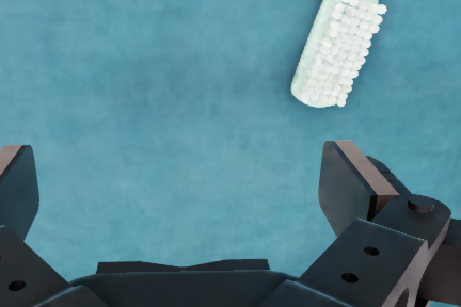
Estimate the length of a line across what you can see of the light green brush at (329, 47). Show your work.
Physical size ≈ 3.7 cm
Edges: (307, 38), (364, 61)
Apparent size = √((364 − 307)² + (61 − 38)²) = 61 px
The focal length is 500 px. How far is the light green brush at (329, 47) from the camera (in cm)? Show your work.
Distance = focal length × physical size / apparent size = 500 × 3.7 / 61 = 30.3 cm
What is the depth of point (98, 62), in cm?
31.9
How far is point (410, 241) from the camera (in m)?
0.09
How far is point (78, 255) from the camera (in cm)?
39.1
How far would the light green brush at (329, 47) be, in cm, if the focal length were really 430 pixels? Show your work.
Distance = focal length × physical size / apparent size = 430 × 3.7 / 61 = 26.1 cm
